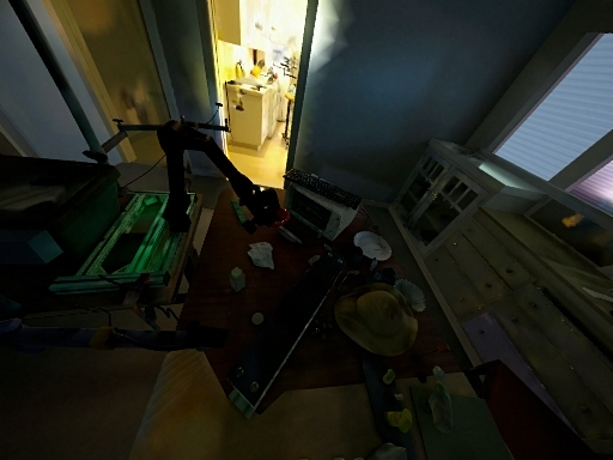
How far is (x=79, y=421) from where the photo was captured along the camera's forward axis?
0.88m

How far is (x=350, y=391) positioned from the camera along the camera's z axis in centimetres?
56.6

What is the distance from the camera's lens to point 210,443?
0.44 m

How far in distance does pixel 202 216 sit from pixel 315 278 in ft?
6.37

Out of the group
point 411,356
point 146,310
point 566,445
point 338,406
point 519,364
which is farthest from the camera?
point 519,364

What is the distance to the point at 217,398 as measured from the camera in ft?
1.64

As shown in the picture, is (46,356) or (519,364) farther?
(519,364)

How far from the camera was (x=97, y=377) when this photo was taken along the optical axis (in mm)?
992

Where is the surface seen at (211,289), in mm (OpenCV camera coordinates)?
(-374, 233, 708)

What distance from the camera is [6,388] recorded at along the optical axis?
904 millimetres

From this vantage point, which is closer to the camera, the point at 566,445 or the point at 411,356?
the point at 411,356

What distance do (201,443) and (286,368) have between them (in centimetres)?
24.9

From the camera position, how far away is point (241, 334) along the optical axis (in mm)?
619

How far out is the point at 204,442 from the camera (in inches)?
17.40

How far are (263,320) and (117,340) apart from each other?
468 millimetres

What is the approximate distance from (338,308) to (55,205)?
0.94 metres

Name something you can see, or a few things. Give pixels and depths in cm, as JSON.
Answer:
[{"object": "drawer", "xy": [492, 289], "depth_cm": 139.9}, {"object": "white crumpled paper towel", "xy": [265, 255], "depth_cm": 85.9}, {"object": "cupboard door", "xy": [453, 189], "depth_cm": 186.1}, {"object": "wide-brimmed hat", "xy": [354, 310], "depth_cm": 69.8}]

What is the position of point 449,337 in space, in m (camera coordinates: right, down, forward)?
(1.252, 0.938, 1.578)
